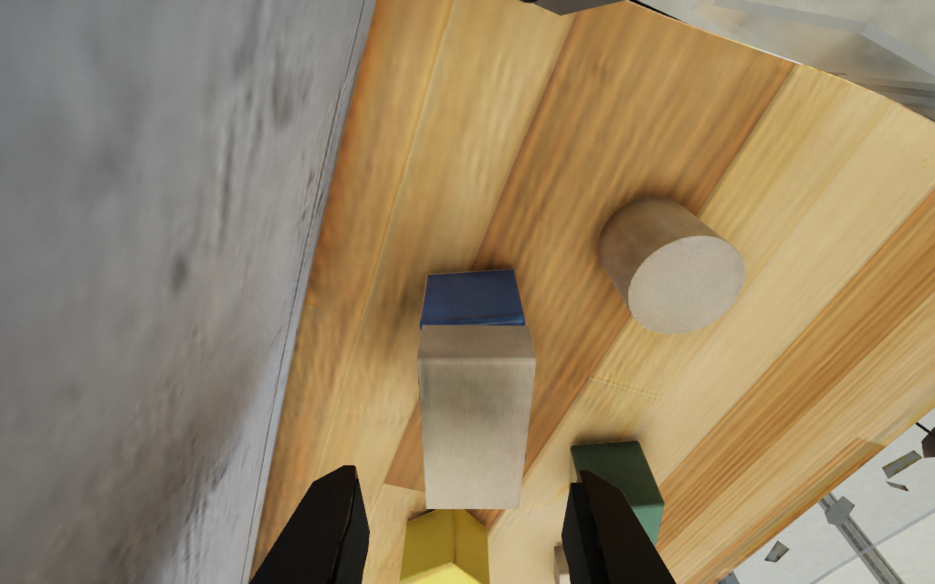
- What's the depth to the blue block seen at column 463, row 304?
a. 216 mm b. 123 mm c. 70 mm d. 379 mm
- b
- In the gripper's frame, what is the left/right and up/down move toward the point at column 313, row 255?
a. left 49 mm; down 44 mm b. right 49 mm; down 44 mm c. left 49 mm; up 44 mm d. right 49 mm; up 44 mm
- c
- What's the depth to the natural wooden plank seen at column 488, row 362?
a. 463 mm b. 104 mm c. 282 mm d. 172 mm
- b
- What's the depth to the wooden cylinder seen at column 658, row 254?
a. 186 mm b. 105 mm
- b
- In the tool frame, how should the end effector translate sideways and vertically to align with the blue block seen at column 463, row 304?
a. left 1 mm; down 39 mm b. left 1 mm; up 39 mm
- b
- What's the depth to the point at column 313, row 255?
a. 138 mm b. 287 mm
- a
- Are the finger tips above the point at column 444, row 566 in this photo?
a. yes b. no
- a
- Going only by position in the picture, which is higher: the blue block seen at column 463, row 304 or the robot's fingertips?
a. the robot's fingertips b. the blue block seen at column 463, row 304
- b
